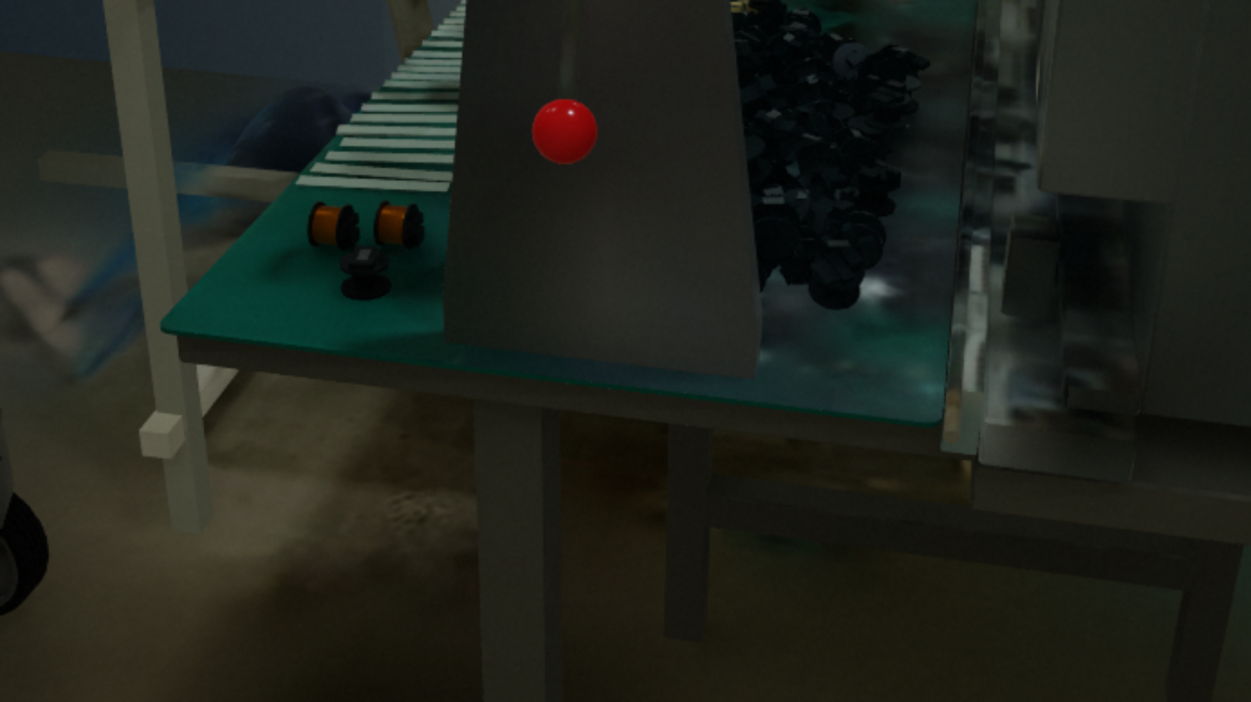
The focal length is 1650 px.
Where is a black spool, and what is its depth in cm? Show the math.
Location: (367, 275)
Opposite edges: (363, 245), (367, 299)
Size in pixels = √((367 − 363)² + (299 − 245)²) = 54 px
Actual size ≈ 3.2 cm
Distance from the camera = focal length × actual size / size in pixels = 1650 × 3.2 / 54 = 97.8 cm
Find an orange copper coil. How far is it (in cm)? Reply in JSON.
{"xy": [320, 217], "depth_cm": 99.5}
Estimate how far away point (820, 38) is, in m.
1.299
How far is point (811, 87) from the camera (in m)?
1.138
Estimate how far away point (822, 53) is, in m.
1.281
